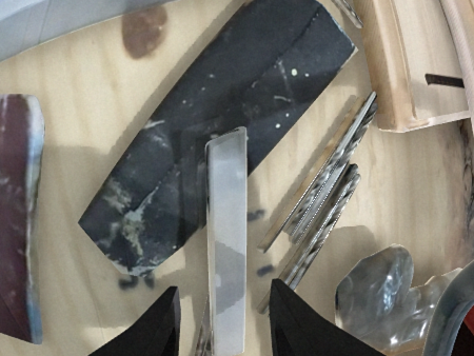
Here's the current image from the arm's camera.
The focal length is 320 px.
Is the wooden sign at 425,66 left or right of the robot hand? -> Right.
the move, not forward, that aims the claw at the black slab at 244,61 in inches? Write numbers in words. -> Zero inches right, three inches up.
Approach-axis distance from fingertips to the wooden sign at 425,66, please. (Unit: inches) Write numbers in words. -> One inch.
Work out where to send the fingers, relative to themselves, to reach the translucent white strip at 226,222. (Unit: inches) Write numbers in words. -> Zero inches right, one inch up, zero inches forward.
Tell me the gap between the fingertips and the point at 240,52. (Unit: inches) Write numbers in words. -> Three inches.
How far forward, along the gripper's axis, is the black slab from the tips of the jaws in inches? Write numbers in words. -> One inch.
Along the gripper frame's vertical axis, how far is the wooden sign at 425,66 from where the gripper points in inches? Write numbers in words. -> Three inches up.
